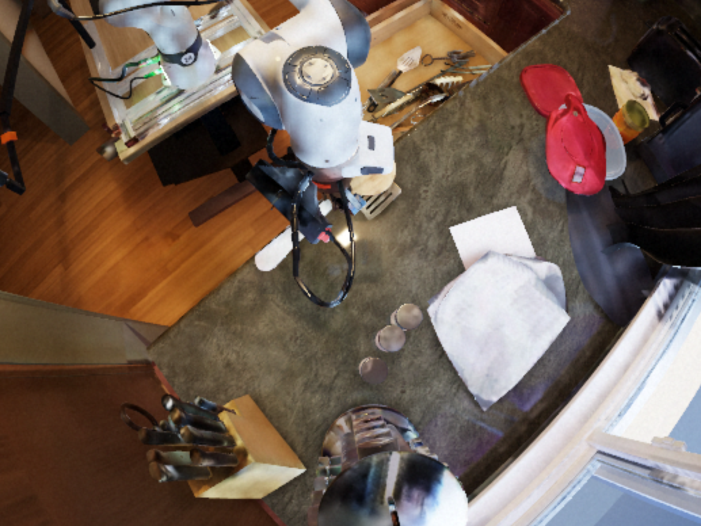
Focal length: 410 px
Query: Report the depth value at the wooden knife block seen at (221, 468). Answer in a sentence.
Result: The depth is 485 millimetres.
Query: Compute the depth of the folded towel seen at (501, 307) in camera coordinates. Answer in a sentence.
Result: That's 725 millimetres.
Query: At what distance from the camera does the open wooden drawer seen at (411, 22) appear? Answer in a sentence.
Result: I'd estimate 1078 millimetres.
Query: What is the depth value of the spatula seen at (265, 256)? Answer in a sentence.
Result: The camera is 685 millimetres from the spatula seen at (265, 256).
